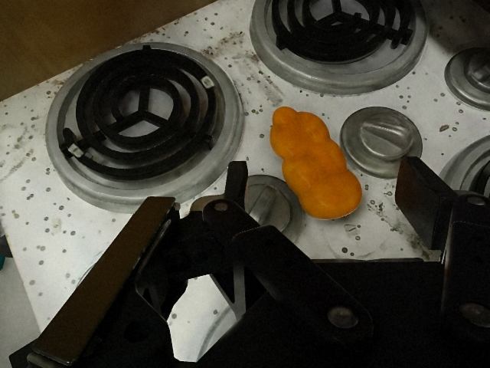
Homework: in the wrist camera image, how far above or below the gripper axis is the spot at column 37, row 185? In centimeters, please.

down: 4.3

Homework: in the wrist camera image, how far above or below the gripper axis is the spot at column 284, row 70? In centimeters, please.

up: 2.2

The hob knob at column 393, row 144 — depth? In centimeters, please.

24.2

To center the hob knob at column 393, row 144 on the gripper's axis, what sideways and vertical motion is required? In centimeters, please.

right: 6.0, then down: 1.4

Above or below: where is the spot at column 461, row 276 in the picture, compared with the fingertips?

below

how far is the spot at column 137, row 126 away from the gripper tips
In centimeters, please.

14.4

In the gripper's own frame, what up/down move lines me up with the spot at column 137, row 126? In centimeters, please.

down: 1.0

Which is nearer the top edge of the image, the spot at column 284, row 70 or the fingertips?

the spot at column 284, row 70

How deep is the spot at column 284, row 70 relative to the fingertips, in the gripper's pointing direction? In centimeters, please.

12.8

